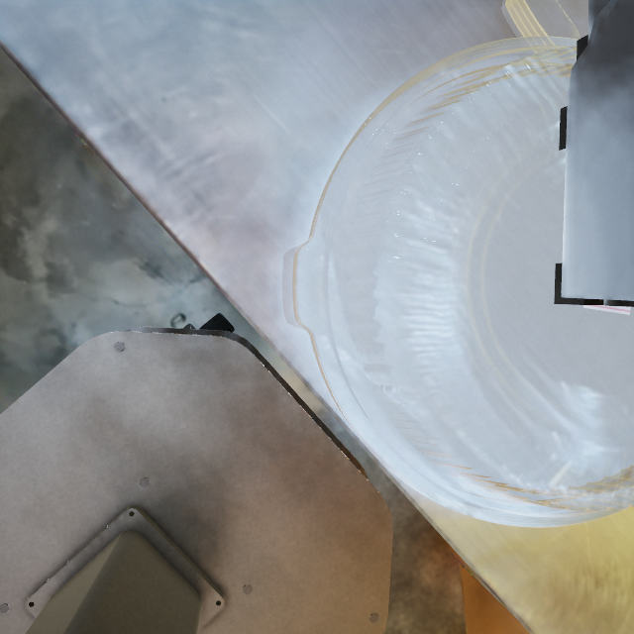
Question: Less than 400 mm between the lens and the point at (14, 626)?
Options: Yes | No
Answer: No

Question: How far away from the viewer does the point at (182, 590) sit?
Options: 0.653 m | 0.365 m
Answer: 0.653 m

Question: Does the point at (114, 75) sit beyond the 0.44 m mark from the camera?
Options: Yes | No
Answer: No

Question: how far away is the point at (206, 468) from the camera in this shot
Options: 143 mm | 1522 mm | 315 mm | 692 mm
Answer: 692 mm

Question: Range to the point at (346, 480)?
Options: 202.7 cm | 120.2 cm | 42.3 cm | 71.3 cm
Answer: 71.3 cm

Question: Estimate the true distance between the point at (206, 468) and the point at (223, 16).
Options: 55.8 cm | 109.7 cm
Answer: 55.8 cm

